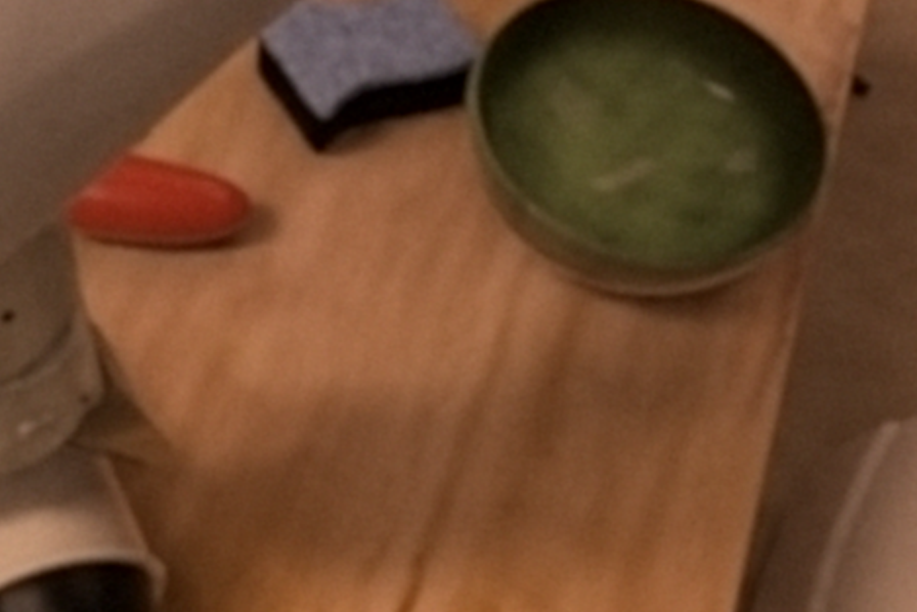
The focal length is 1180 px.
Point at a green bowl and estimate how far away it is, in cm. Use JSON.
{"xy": [567, 114], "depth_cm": 66.7}
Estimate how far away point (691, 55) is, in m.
0.669
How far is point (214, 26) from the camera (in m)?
0.251
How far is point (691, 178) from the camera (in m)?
0.654
